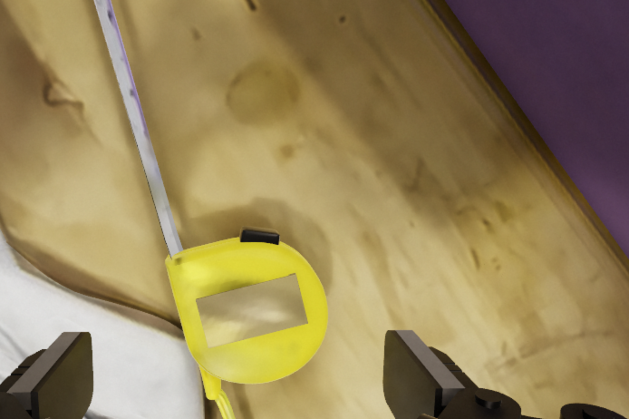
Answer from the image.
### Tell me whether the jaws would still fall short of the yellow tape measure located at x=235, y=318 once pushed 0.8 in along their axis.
yes

